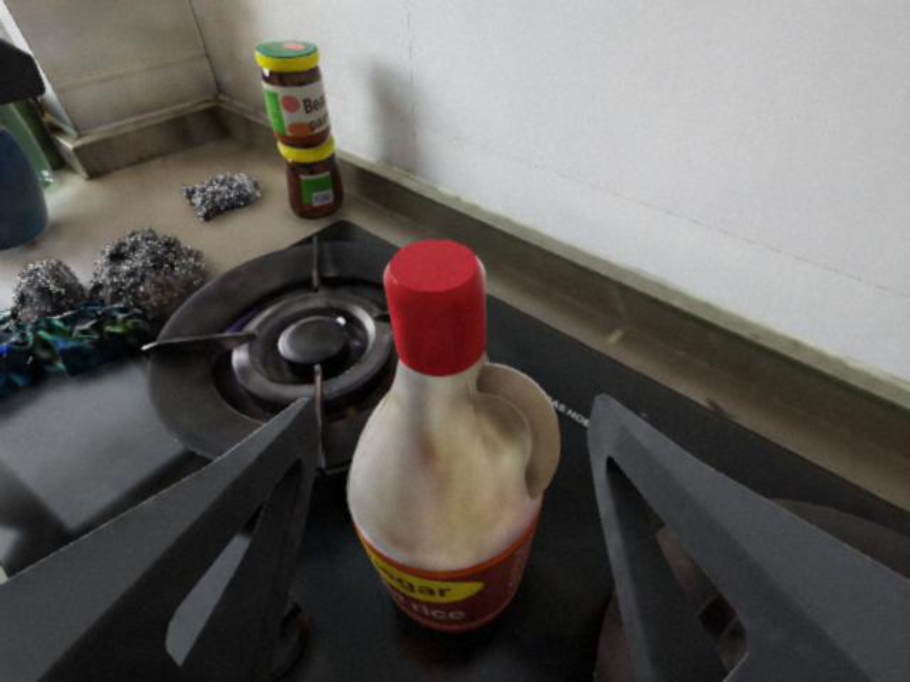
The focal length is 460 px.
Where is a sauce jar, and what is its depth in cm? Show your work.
Position in the image: (286, 98)
Opposite edges: (288, 58), (316, 218)
Size in the image = sqrt((316 - 288)**2 + (218 - 58)**2) = 162 px
Actual size ~ 17.3 cm
Distance = focal length * actual size / size in the image = 460 * 17.3 / 162 = 49.1 cm
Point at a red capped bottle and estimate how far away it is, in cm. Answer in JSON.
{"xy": [417, 471], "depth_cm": 16.7}
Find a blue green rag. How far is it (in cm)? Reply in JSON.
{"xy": [90, 338], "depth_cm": 39.4}
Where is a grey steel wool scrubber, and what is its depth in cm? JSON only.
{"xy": [140, 276], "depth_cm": 45.7}
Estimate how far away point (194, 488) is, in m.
0.07
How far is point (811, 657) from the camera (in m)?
0.05
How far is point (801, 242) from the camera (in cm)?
33.6
